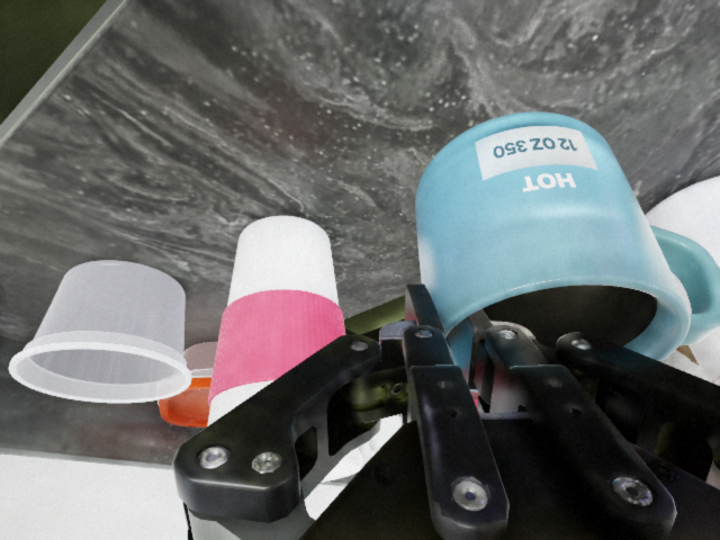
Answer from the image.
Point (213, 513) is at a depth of 8cm.
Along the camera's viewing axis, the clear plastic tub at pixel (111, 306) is 31cm out.
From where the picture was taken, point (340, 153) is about 26cm away.
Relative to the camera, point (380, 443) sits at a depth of 68cm.
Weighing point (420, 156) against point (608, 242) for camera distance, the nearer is point (608, 242).
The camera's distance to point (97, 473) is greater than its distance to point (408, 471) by 38cm.
